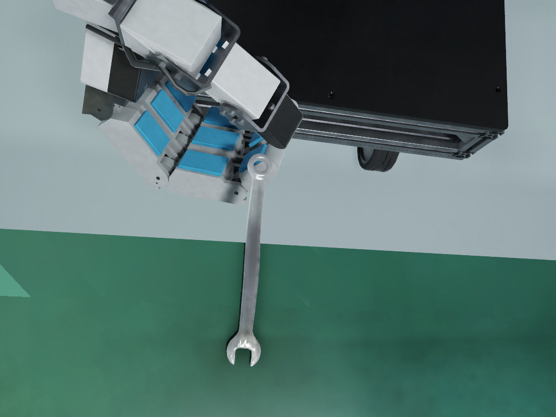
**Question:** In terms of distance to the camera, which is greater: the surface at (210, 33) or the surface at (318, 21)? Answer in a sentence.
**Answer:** Comparing how far the surface at (210, 33) and the surface at (318, 21) are from the camera, the farther is the surface at (318, 21).

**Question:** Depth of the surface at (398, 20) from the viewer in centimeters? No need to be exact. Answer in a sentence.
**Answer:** The z-distance from the camera to the surface at (398, 20) is 89 centimeters.

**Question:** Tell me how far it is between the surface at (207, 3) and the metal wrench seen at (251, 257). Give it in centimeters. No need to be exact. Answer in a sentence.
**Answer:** A string stretched from the surface at (207, 3) to the metal wrench seen at (251, 257) would measure 14 centimeters.

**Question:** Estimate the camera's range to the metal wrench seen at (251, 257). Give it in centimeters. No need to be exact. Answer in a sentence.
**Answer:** The distance from the camera to the metal wrench seen at (251, 257) is 37 centimeters.

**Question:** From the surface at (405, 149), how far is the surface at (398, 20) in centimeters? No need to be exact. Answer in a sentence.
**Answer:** The surface at (405, 149) and the surface at (398, 20) sit about 20 centimeters from each other.

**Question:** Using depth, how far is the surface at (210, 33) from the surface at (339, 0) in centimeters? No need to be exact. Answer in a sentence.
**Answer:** As the crow flies, the surface at (210, 33) to the surface at (339, 0) is 61 centimeters.

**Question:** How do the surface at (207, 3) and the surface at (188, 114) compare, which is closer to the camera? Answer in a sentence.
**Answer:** In the depth comparison of the surface at (207, 3) and the surface at (188, 114), the closer one is the surface at (207, 3).

